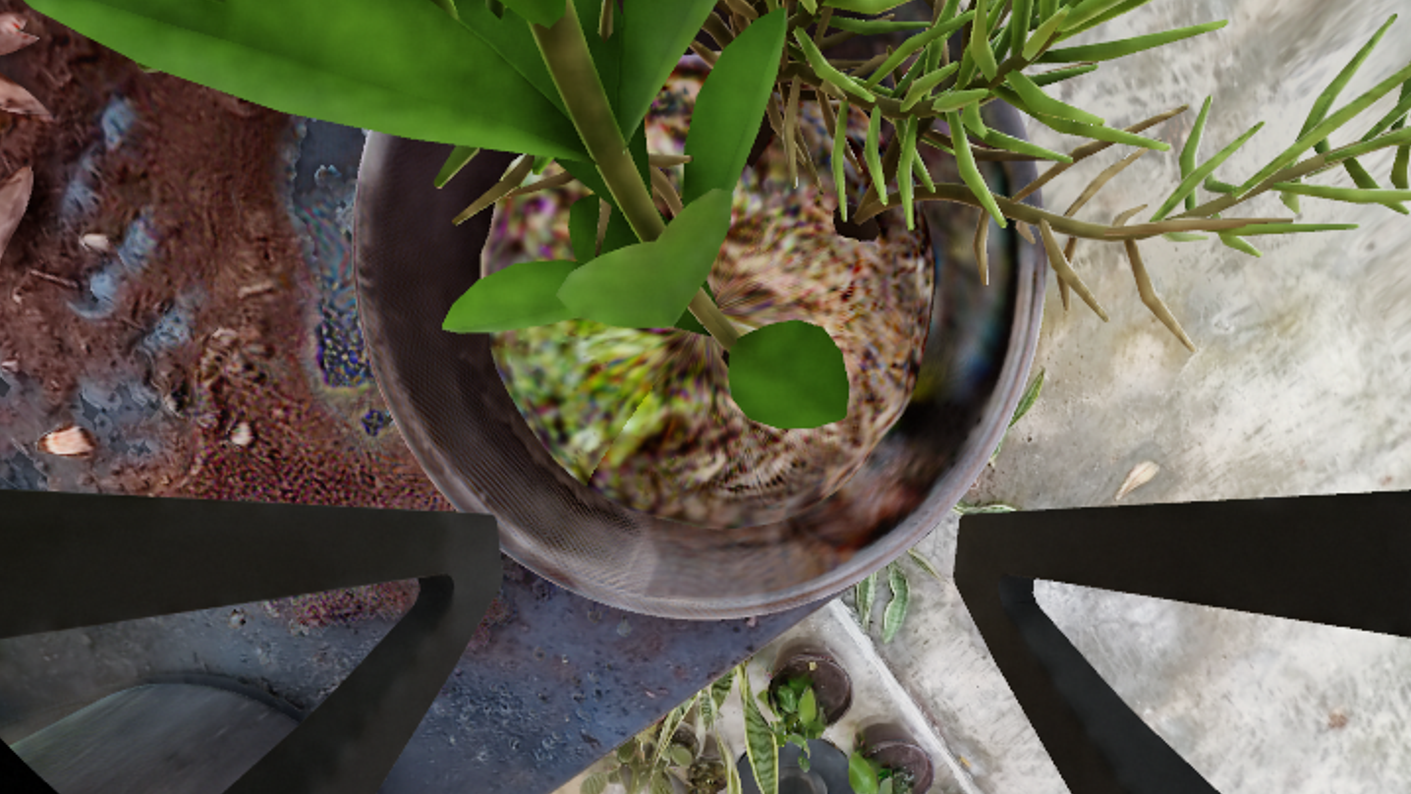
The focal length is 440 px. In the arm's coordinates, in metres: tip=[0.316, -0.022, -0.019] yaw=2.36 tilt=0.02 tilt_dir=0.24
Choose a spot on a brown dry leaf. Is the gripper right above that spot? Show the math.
Brown dry leaf: at (14, 195)
Going straight down, the gripper lands at: (733, 472)
Error right in the picture ≈ -0.332 m
Error up in the picture ≈ 0.109 m
Picture right, in the arm's axes = (cos(yaw), sin(yaw)) = (cos(2.36), sin(2.36)) = (-0.710, 0.704)
Picture up, in the arm's axes = (-sin(yaw), cos(yaw)) = (-0.704, -0.710)
Move = error right × picture right + error up × picture up = -0.332 × (-0.710, 0.704) + 0.109 × (-0.704, -0.710) = (0.159, -0.311) m
New position = tip + move = (0.316, -0.022) + (0.159, -0.311) = (0.475, -0.333) m
Length of the move = √(0.159² + (-0.311)²) = 0.349 m
Lined up (within 0.02 m)? 0.349 ≥ 0.02, so no
